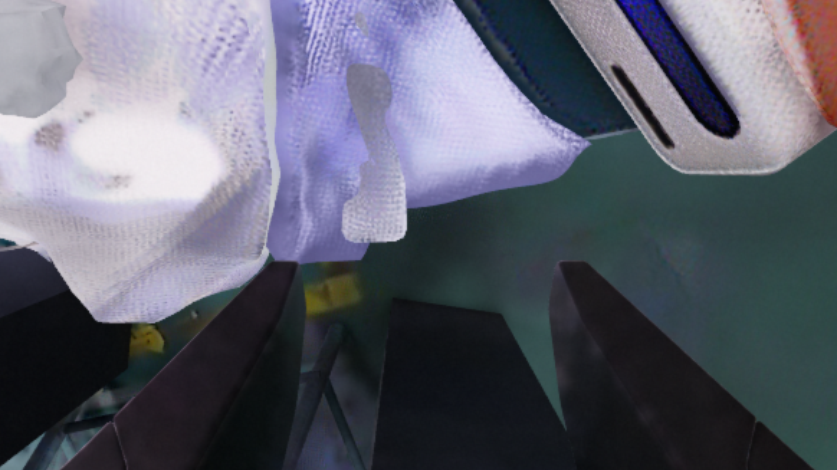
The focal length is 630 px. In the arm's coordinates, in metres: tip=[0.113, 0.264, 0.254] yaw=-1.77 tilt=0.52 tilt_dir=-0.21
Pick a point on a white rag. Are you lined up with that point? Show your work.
White rag: pixel (479, 121)
Where the gripper would land: (417, 202)
Error right in the image ≈ 0.024 m
Error up in the image ≈ 0.031 m
Image right, in the arm's axes = (cos(yaw), sin(yaw)) = (cos(-1.77), sin(-1.77)) = (-0.198, -0.980)
Image up, in the arm's axes = (-sin(yaw), cos(yaw)) = (0.980, -0.198)
Move = error right * image right + error up * image up = 0.024 * (-0.198, -0.980) + 0.031 * (0.980, -0.198) = (0.026, -0.030) m
Target = tip + move = (0.113, 0.264) + (0.026, -0.030) = (0.139, 0.234) m
Distance to move = sqrt(0.026^2 + (-0.030)^2) = 0.040 m
Lined up (within 0.02 m)? 0.040 >= 0.02, so no
